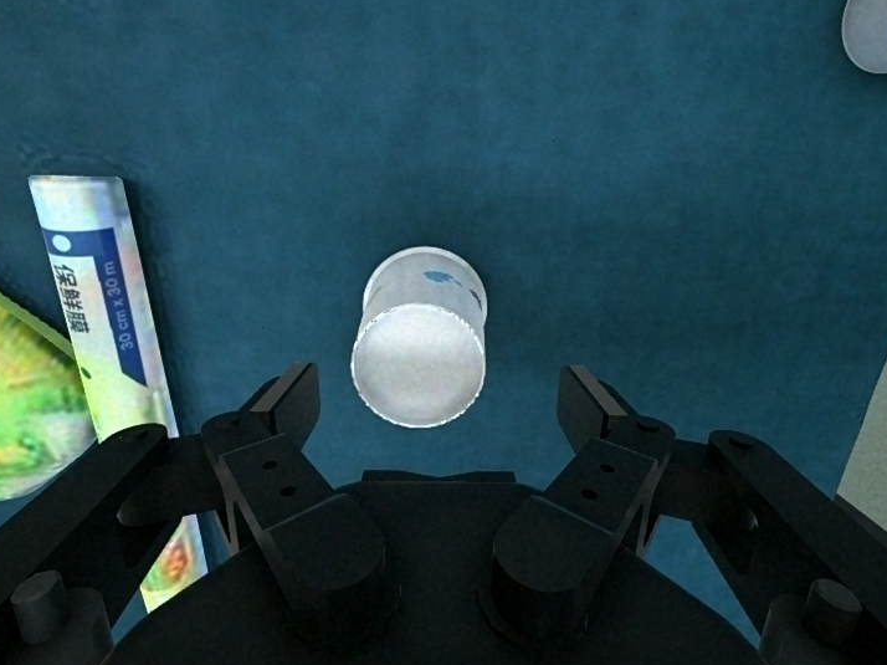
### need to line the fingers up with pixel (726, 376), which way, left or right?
right

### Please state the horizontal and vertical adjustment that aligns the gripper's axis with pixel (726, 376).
right 18.2 centimeters, then down 4.2 centimeters

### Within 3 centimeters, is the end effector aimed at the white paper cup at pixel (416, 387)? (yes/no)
yes

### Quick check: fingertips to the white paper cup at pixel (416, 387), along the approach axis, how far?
approx. 1.6 centimeters

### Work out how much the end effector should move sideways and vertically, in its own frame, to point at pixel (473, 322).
right 1.4 centimeters, then up 1.7 centimeters

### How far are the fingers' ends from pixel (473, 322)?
approx. 3.0 centimeters

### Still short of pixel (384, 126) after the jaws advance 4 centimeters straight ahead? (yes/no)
yes

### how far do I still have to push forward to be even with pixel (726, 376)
approx. 10.0 centimeters

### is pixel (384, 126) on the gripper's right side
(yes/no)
no

